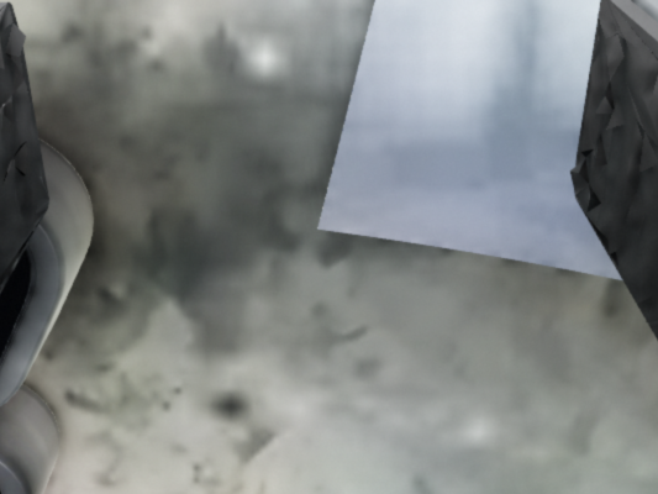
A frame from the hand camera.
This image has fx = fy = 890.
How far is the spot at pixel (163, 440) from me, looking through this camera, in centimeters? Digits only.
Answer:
18.8
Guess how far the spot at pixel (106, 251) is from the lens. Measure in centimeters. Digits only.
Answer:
16.5
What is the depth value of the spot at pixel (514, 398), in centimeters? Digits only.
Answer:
18.4
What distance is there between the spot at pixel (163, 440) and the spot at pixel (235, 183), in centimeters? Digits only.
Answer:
6.2
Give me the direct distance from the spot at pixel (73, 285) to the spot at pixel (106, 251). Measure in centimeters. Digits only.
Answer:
1.0
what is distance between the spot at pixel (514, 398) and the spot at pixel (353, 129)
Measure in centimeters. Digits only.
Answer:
7.2
